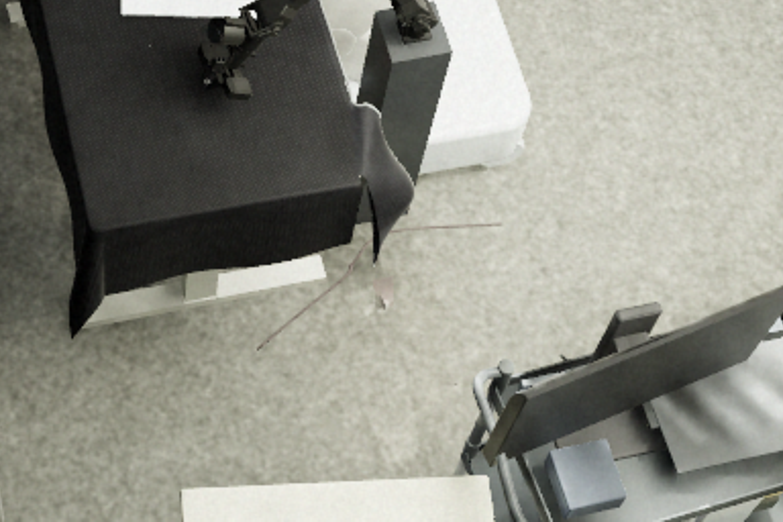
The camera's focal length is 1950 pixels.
1. Give your best guess for how wide the small grey box at (578, 494) is. In m, please.
About 0.13 metres.
2. how far away is the small grey box at (578, 494) from the camera in this shot
In m, please.
Around 3.70 metres.
